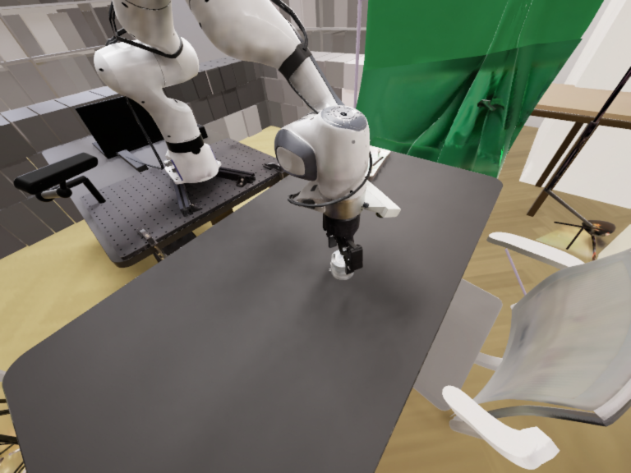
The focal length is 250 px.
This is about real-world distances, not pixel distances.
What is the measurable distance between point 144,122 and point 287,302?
47.28 inches

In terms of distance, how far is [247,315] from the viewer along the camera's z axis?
57.2 centimetres

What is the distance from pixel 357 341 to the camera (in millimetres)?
516

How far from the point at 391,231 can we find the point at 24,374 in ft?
2.94

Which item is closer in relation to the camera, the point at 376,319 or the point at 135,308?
the point at 376,319

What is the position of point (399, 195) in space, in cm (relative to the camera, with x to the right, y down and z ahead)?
(28.9, -14.2, 85.9)

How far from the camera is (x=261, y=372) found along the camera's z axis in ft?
1.59

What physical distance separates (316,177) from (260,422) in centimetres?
43.1

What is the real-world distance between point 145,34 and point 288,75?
36.7 centimetres

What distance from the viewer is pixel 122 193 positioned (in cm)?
93.8

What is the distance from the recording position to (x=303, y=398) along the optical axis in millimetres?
449

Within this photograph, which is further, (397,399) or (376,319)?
(376,319)

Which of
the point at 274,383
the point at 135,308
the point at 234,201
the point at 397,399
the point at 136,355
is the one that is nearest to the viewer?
the point at 397,399

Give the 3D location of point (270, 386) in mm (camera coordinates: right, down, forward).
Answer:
(-83, 279, 466)

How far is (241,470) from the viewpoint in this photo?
1.266 ft

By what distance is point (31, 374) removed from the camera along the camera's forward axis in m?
0.51

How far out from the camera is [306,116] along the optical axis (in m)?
0.46

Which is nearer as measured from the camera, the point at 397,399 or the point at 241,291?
the point at 397,399

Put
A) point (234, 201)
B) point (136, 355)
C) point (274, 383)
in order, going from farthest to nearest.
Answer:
point (234, 201) → point (136, 355) → point (274, 383)

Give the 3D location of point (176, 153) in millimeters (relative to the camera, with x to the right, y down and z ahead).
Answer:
(-448, -268, 806)

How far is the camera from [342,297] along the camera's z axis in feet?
1.94

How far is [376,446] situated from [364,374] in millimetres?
103

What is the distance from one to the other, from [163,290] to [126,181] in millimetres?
625
